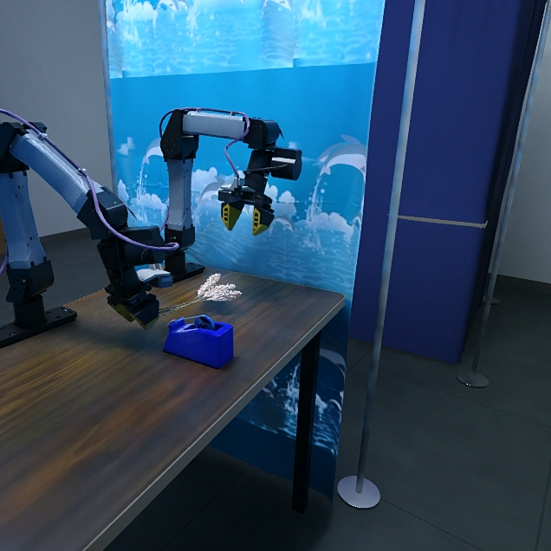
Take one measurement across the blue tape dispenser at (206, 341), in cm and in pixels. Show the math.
True span: about 13.7 cm
Edges: (168, 330), (233, 350)
Span in the image = sqrt((233 - 168)^2 + (350 - 330)^2) = 68 px
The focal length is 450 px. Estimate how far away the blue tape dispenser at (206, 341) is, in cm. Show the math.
Depth = focal length * true span / span in the image = 450 * 13.7 / 68 = 90.7 cm
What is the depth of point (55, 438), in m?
0.679
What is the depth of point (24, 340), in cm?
97.8
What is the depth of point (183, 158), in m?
1.196
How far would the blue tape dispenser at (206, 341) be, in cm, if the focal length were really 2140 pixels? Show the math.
Depth = focal length * true span / span in the image = 2140 * 13.7 / 68 = 431.1 cm
